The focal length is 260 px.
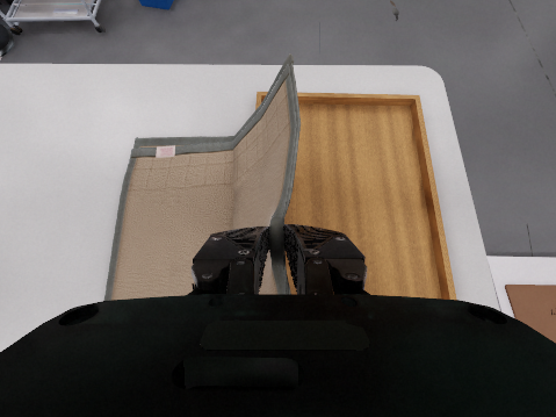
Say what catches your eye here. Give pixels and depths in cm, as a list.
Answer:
- wooden tray (381, 101): 40.9 cm

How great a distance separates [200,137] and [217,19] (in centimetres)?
164.4

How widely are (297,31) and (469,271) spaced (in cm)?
169.4

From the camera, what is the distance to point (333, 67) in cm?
45.1

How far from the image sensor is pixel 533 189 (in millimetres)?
1223

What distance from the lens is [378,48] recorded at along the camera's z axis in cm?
150.6

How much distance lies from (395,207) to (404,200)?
1.8 cm

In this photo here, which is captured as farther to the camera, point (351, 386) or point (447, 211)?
point (447, 211)

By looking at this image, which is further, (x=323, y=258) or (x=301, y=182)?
(x=301, y=182)

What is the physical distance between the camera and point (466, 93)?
139.9 cm

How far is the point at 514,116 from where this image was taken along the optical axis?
1351 millimetres

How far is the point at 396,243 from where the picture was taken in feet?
1.152

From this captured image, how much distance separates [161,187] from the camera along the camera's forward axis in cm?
37.5

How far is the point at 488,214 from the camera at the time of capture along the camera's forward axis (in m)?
1.187

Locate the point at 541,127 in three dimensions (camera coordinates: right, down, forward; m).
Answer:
(1.367, -0.427, 1.330)

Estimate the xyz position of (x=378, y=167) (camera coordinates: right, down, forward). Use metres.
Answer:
(0.152, -0.062, 0.384)

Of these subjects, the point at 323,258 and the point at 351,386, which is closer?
the point at 351,386
